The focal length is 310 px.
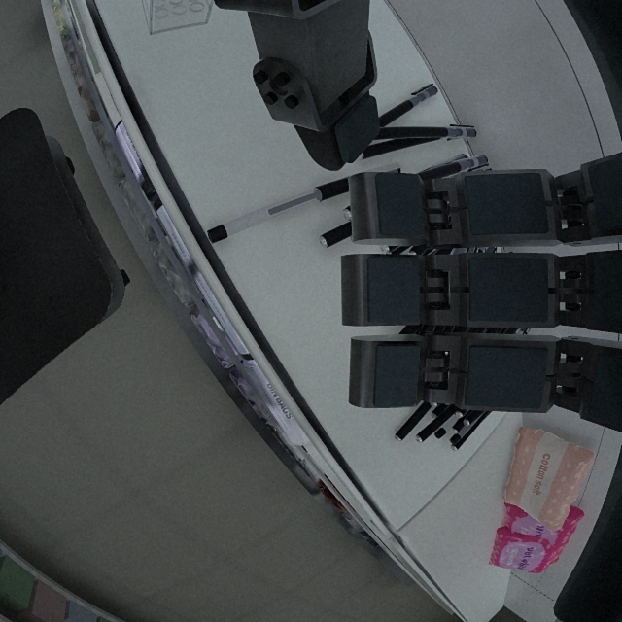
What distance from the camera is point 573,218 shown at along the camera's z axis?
0.080 metres

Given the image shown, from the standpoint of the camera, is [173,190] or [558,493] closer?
[173,190]

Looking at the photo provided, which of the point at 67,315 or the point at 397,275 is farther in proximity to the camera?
the point at 67,315

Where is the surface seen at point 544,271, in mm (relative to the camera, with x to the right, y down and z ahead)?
(80, -13, 83)

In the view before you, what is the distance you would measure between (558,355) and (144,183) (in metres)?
0.424

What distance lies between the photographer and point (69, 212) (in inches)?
17.96

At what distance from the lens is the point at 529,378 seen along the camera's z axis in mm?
85

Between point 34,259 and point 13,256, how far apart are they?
5.9cm

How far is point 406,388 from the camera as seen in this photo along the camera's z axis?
100 mm

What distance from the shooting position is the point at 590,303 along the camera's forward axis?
0.073 m

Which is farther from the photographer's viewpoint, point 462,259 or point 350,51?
point 462,259

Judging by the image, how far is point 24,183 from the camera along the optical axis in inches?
15.58

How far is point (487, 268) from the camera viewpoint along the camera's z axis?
9.2cm

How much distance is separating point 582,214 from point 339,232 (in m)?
0.141

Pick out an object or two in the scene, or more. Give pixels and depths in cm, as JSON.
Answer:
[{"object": "black pen", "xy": [409, 427], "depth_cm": 24.8}, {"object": "magenta pouch", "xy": [528, 557], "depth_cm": 39.0}, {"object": "clear barrelled pen", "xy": [258, 217], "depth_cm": 17.2}, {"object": "pale pink pouch", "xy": [565, 467], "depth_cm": 28.5}]

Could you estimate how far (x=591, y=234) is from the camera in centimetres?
7.2

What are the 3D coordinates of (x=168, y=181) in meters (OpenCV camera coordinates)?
(-0.086, -0.078, 0.159)

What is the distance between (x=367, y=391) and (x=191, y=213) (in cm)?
14.2
